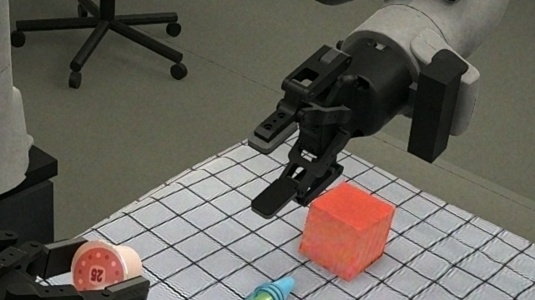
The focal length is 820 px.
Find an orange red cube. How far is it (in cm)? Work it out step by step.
Location: (335, 227)
Endpoints: (325, 269), (365, 192)
Apparent size = sqrt((365 - 325)^2 + (269 - 192)^2) = 87 px
Real size ≈ 9.8 cm
Depth = focal length * real size / apparent size = 820 * 9.8 / 87 = 92.4 cm
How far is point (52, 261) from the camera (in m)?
0.531
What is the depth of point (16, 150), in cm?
94.4
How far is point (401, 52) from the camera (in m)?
0.693
